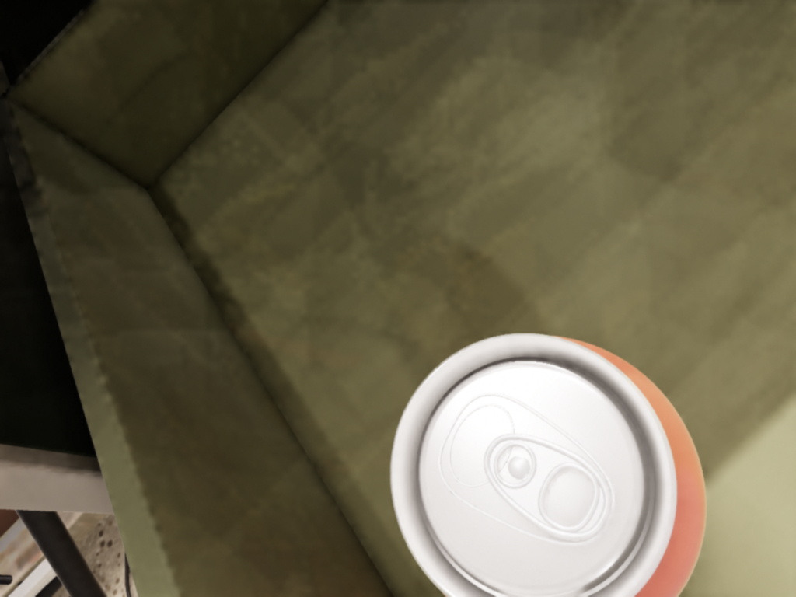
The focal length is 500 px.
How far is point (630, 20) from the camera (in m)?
0.274
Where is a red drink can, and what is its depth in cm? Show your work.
Position in the image: (584, 514)
Edges: (390, 465), (700, 465)
Size in pixels = 700 − 390 = 310 px
Real size ≈ 6.1 cm
Distance = focal length × real size / size in pixels = 500 × 6.1 / 310 = 9.8 cm
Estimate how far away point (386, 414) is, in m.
0.245
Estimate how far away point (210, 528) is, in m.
0.156
